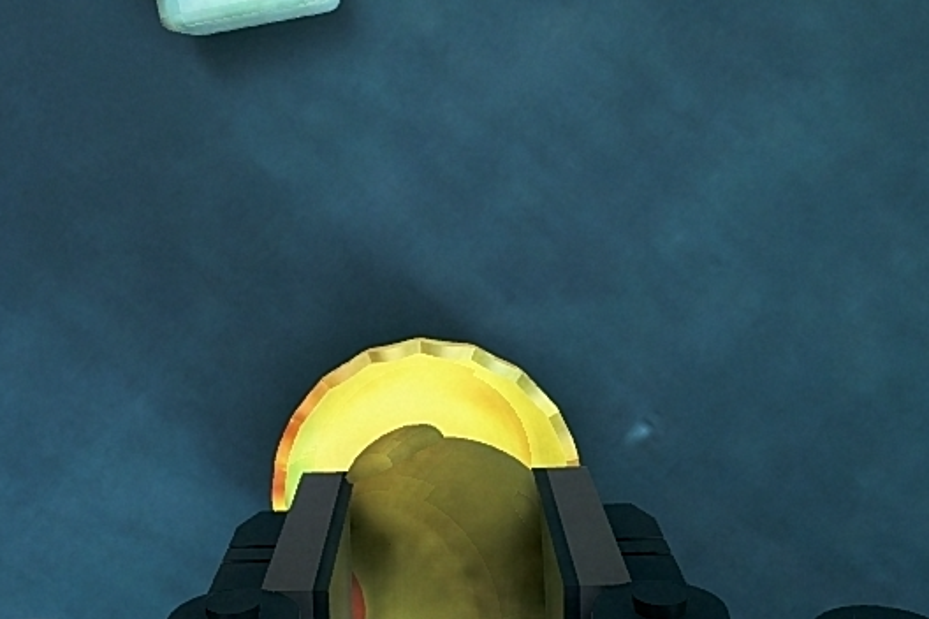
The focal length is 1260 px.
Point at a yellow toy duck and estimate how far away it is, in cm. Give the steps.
Position in the image: (477, 549)
Endpoints: (352, 573), (543, 569)
Span in the image = sqrt((543 - 352)**2 + (573 - 569)**2) = 191 px
Actual span ~ 2.2 cm
Depth = focal length * actual span / span in the image = 1260 * 2.2 / 191 = 14.5 cm
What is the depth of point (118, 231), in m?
0.197
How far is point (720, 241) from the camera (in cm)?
19.6
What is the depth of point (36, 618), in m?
0.210
